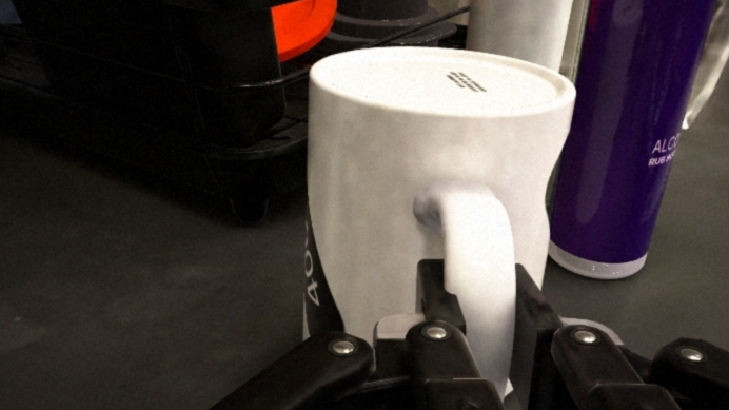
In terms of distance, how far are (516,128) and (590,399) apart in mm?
87

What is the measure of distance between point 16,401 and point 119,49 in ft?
0.525

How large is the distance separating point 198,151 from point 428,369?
8.34 inches

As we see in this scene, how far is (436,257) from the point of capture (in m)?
0.185

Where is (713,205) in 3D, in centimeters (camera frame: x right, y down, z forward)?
(19.5, 0.0, 35.6)

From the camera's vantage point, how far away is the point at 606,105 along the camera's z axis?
25.5 centimetres

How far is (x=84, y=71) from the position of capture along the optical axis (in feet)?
1.088

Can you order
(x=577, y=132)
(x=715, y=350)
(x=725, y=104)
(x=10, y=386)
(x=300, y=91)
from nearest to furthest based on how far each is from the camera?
(x=715, y=350) < (x=10, y=386) < (x=577, y=132) < (x=300, y=91) < (x=725, y=104)

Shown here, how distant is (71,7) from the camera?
0.304 meters

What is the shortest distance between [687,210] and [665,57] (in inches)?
5.55

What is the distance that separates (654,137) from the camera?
0.838 feet

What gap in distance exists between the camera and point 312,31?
41.2 cm

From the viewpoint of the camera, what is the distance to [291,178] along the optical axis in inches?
12.64

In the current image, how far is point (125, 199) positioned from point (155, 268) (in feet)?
0.241

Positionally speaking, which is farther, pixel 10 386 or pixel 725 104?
pixel 725 104

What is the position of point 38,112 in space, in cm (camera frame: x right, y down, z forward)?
(-19.3, -5.5, 38.2)

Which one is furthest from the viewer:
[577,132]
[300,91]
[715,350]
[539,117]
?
[300,91]

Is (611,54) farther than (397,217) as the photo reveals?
Yes

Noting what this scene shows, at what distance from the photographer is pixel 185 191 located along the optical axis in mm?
363

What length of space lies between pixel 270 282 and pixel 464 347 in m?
0.181

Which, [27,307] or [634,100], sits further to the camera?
[27,307]

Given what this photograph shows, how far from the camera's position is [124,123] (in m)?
0.322

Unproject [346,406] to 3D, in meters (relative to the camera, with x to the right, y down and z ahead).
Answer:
(-0.003, 0.036, 0.114)
